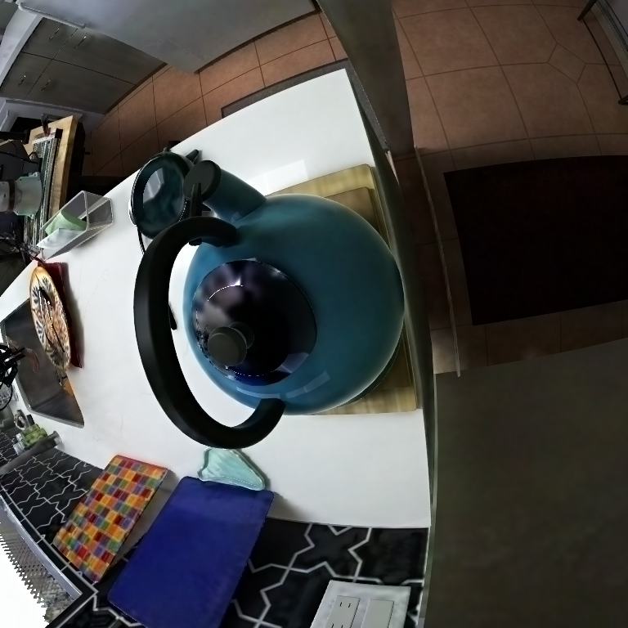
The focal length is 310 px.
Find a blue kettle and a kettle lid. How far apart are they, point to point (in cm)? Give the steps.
Blue kettle: at (367, 325), depth ~ 21.9 cm
Kettle lid: at (252, 325), depth ~ 20.9 cm
Difference across the image ~ 7.9 cm
Depth difference = 21.9 - 20.9 = 1.0 cm
Total distance = sqrt(difference across the image**2 + depth difference**2) = sqrt(7.9**2 + 1.0**2) = 8.0 cm
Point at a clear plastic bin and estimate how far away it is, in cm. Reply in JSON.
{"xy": [91, 208], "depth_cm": 40.5}
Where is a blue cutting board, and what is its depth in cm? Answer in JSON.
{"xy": [227, 519], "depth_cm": 43.8}
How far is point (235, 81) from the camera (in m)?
1.23
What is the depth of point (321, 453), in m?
0.42
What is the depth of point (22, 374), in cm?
97.5
